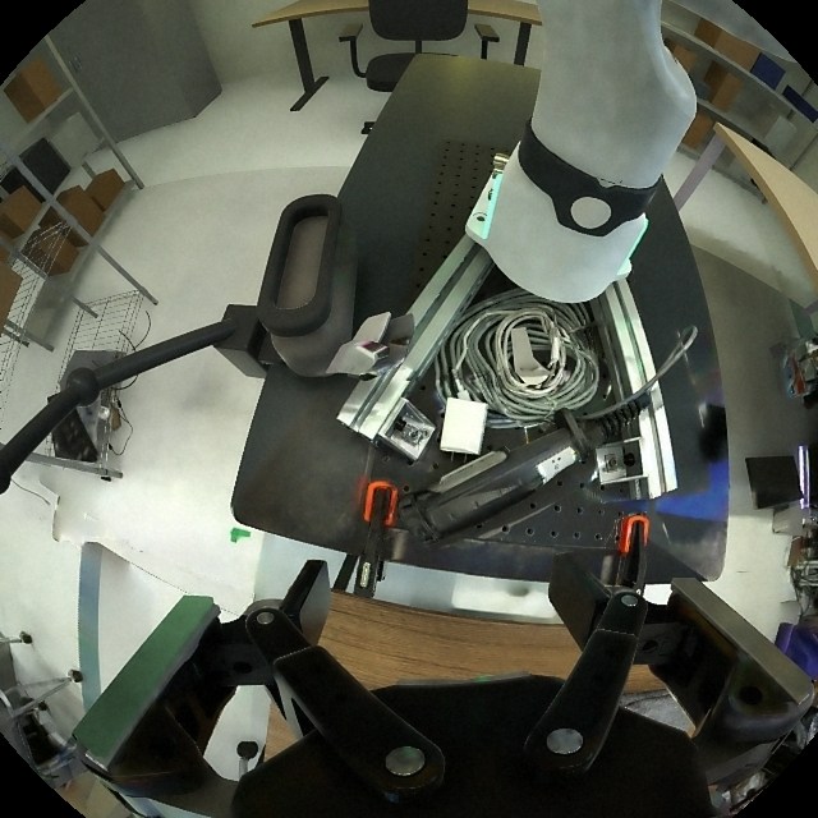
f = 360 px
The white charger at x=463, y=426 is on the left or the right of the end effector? right
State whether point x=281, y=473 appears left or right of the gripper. left
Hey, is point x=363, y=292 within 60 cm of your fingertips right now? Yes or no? yes
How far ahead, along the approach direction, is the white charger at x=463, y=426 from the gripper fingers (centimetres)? approx. 18.5 cm
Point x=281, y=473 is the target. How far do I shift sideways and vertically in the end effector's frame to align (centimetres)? 14.4 cm to the left, 1.3 cm down
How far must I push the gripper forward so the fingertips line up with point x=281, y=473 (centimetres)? approx. 21.6 cm
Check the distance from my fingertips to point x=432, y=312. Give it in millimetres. approx. 273 mm
